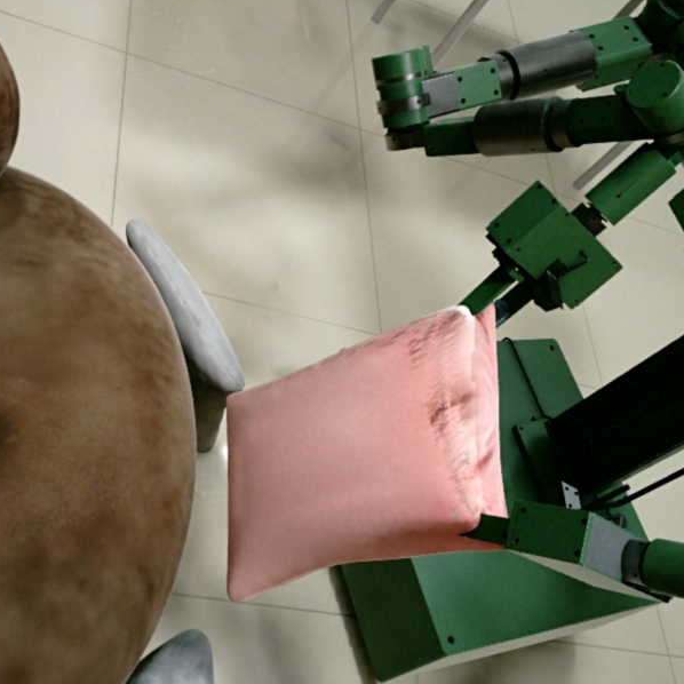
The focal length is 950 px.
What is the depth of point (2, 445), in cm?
107.4
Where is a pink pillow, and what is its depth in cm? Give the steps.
Position in the image: (339, 470)
Endpoints: (341, 351), (382, 560)
Size in the image = √((382 - 341)² + (560 - 351)²) = 213 px
Real size ≈ 23.8 cm
Distance from the camera = focal length × real size / size in the image = 950 × 23.8 / 213 = 106.2 cm
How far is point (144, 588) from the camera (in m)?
1.074
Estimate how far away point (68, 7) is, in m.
2.118
